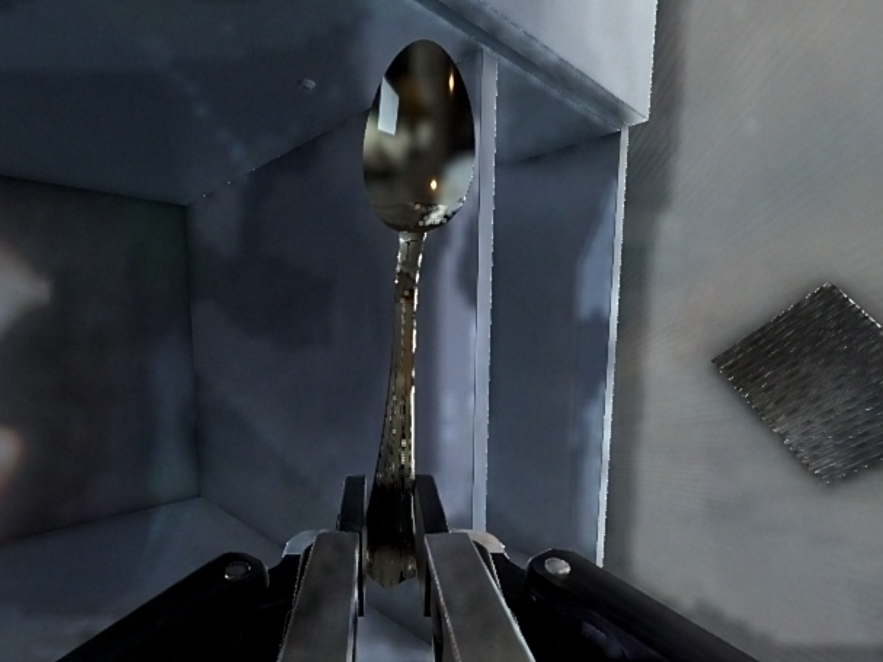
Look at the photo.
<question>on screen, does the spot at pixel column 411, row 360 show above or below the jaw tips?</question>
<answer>Above.</answer>
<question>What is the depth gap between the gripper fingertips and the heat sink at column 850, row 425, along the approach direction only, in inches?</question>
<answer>3.5 inches.</answer>
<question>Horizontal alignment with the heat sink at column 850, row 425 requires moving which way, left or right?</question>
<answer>Right.</answer>
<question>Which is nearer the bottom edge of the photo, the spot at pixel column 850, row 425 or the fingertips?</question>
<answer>The fingertips.</answer>
